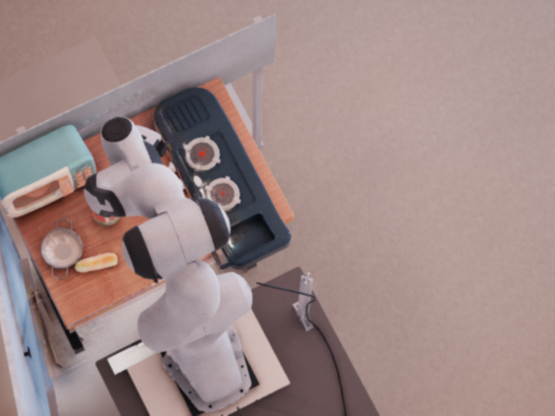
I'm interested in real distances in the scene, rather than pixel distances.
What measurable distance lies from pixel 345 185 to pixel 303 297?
109.8 cm

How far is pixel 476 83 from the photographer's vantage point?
5.385 metres

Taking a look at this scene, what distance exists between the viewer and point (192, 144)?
14.802 feet

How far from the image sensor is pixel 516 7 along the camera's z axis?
5.456 metres

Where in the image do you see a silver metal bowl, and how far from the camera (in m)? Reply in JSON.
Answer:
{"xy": [55, 250], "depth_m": 4.477}

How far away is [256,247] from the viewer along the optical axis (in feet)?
14.673

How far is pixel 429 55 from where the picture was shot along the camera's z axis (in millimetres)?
5409

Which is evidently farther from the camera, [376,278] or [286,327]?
[376,278]

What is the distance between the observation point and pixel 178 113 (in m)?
4.540

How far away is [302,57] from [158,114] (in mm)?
959

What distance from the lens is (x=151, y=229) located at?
3758 millimetres

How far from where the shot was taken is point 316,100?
17.596 feet

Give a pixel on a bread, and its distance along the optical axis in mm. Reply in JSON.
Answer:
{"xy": [98, 262], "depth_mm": 4443}

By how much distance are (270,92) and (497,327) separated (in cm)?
91.7

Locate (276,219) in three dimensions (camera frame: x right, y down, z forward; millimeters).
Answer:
(-3, 27, 4461)

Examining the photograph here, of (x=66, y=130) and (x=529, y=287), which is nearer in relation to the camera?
(x=66, y=130)

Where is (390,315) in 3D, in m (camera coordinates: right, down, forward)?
(0.308, 0.294, 5.182)

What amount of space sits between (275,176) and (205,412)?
3.608ft

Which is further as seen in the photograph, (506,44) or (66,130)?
(506,44)
